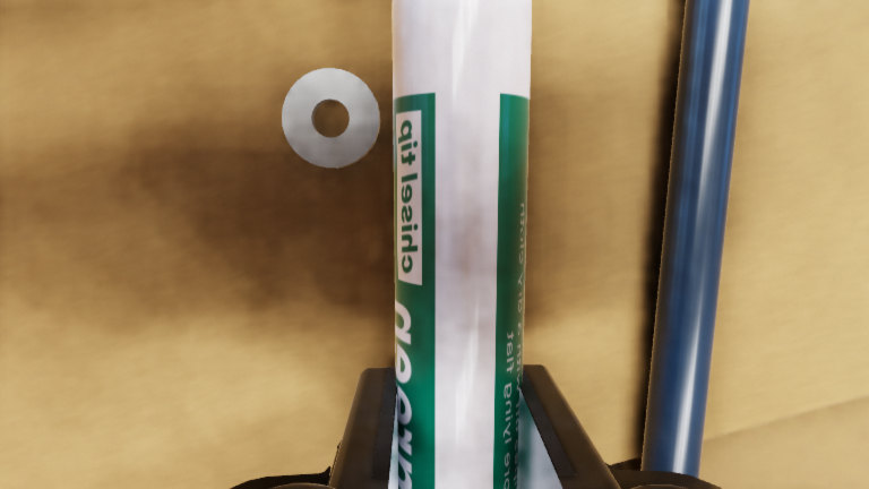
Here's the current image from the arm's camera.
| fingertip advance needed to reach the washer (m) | 0.017 |
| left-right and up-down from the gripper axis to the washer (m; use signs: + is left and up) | [0.024, 0.056] |
